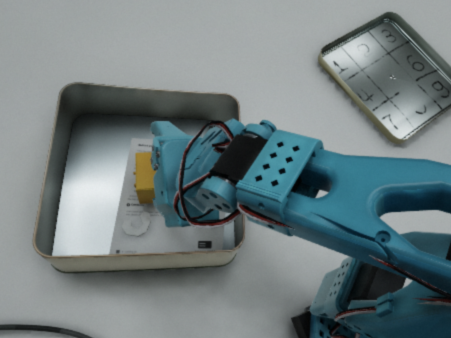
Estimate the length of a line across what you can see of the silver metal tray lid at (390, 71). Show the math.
Physical size: about 17.6 cm
Edges: (353, 30), (434, 119)
Apparent size = sqrt((434 - 353)^2 + (119 - 30)^2) = 120 px
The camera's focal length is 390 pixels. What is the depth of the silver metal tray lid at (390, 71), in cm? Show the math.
Depth = focal length * physical size / apparent size = 390 * 17.6 / 120 = 57.2 cm
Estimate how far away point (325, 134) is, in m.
0.50
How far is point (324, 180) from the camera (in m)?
0.22
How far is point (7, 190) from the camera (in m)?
0.38
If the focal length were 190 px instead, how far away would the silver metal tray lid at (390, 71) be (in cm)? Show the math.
Depth = focal length * physical size / apparent size = 190 * 17.6 / 120 = 27.9 cm
